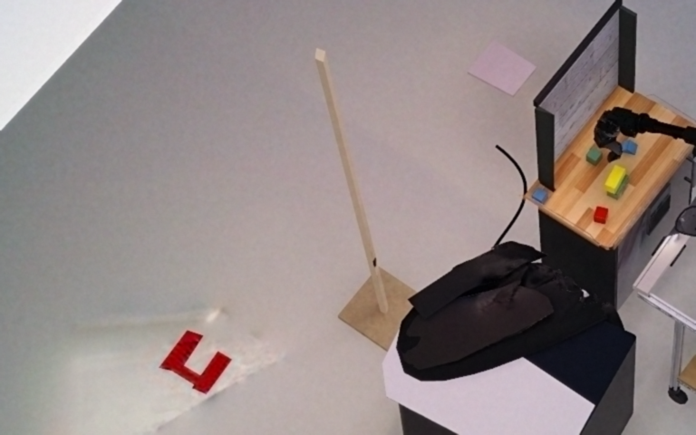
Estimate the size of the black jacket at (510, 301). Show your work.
True size ≈ 43.3 cm
Endpoints: (398, 335), (574, 282)
Size in pixels = √((574 − 398)² + (335 − 282)²) = 184 px
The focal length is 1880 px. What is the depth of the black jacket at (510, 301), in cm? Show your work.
Distance = focal length × true size ÷ size in pixels = 1880 × 43.3 ÷ 184 = 442.4 cm
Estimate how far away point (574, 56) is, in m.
4.28
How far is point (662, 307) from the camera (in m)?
4.41
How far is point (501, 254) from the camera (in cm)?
447.7
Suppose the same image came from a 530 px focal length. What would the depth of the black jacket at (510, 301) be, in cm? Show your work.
Distance = focal length × true size ÷ size in pixels = 530 × 43.3 ÷ 184 = 124.7 cm
